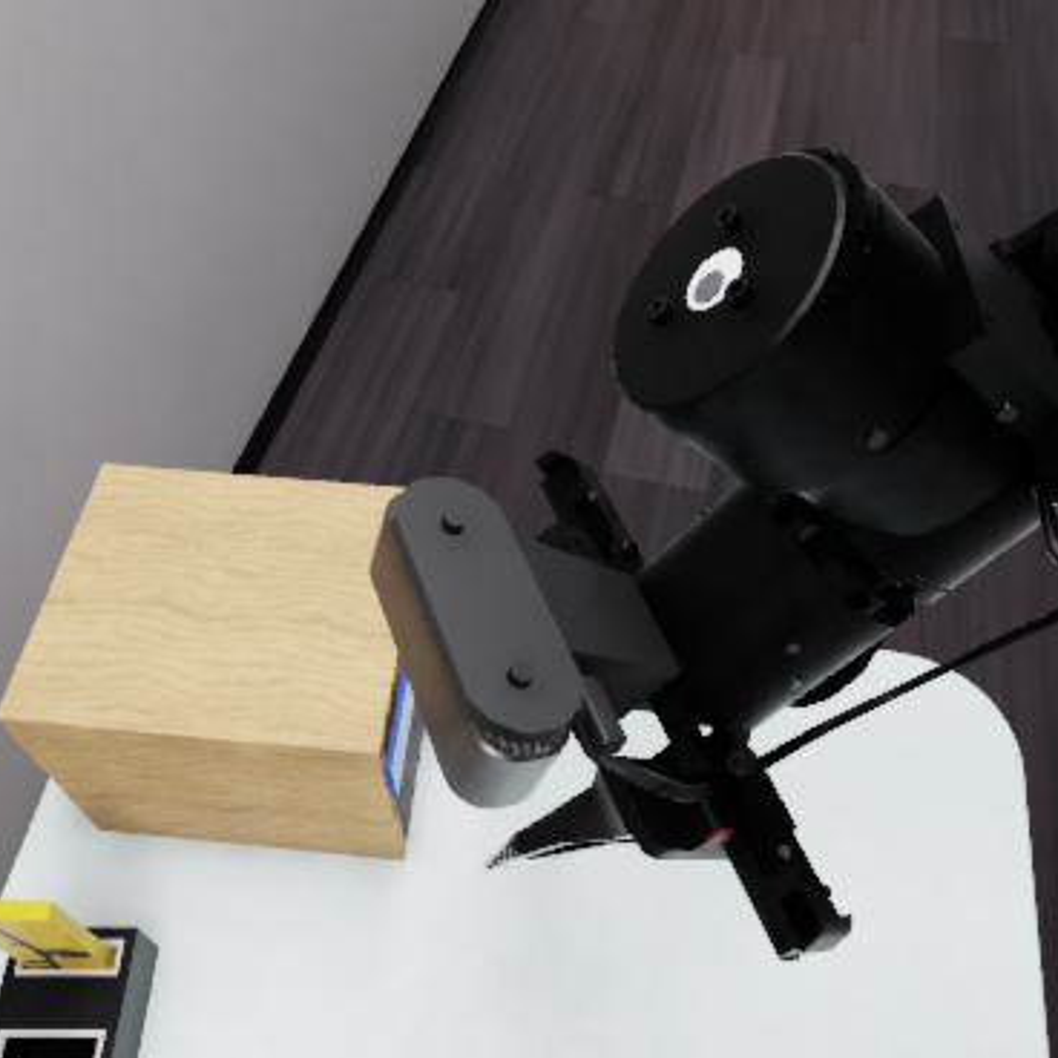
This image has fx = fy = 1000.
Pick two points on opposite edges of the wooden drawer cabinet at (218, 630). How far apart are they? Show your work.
True span ≈ 16.5 cm
Opposite edges: (198, 839), (234, 474)
Apparent span = √((234 - 198)² + (839 - 474)²) = 367 px
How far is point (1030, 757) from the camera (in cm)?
120.6
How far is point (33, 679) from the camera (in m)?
0.380
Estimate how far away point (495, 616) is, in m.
0.230
